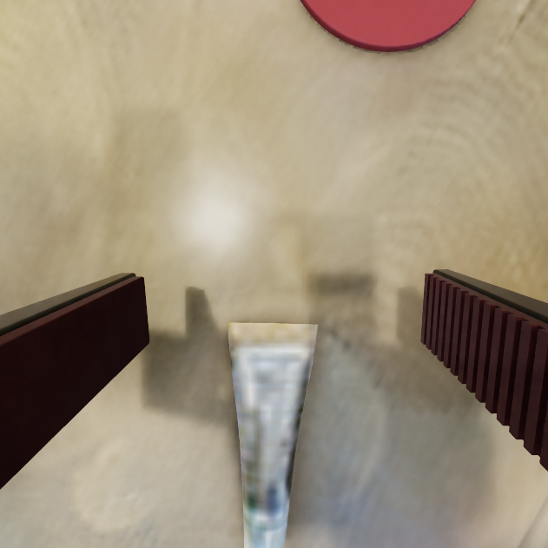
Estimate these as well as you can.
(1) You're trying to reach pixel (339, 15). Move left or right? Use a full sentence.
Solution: Horizontally, pixel (339, 15) is offset from the gripper to the right.
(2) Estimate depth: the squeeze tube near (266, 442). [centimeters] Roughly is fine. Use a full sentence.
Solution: The distance between the lens and the squeeze tube near (266, 442) is 15cm.
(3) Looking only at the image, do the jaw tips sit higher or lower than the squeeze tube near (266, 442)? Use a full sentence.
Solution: The jaw tips are higher in the image.
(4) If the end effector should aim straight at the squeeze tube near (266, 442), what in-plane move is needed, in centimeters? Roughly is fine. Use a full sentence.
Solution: In the wrist camera view, aligning the jaws with the squeeze tube near (266, 442) takes a move of 1cm left and 7cm down.
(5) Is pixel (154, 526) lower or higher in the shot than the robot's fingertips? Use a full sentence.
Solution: Pixel (154, 526) is lower in the shot.
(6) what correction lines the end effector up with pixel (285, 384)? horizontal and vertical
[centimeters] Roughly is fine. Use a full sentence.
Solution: To line the gripper up with pixel (285, 384), it should move 0cm right and 4cm down.
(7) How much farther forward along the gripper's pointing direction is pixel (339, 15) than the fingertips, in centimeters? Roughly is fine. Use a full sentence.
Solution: Projected onto the approach axis, the distance from the fingertips to pixel (339, 15) comes to 5cm.
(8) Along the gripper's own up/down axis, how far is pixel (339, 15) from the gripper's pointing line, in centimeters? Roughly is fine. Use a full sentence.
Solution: Measured in the wrist cam image, pixel (339, 15)'s vertical distance from the end effector's aim line is 11cm up.
